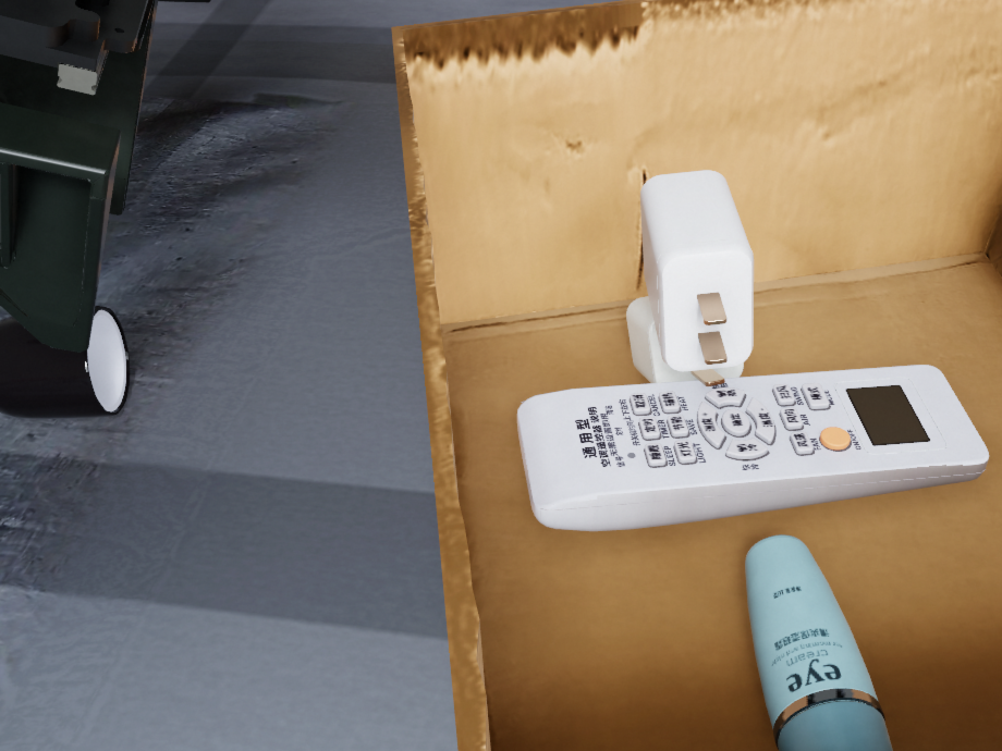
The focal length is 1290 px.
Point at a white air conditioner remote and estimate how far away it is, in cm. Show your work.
Position in the image: (710, 432)
Endpoints: (524, 464), (977, 433)
Size in pixels = √((977 - 524)² + (464 - 433)²) = 454 px
Physical size ≈ 13.3 cm
Distance from the camera = focal length · physical size / size in pixels = 1290 · 13.3 / 454 = 37.8 cm
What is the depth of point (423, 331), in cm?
26.8
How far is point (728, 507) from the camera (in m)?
0.36
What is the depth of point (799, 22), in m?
0.40
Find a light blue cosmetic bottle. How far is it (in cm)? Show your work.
Position in the image: (783, 603)
Endpoints: (753, 648), (847, 623)
Size in pixels = √((847 - 753)² + (648 - 623)²) = 97 px
Physical size ≈ 2.4 cm
Distance from the camera = focal length · physical size / size in pixels = 1290 · 2.4 / 97 = 31.9 cm
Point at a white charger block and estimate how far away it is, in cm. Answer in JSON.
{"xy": [706, 279], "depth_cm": 34.8}
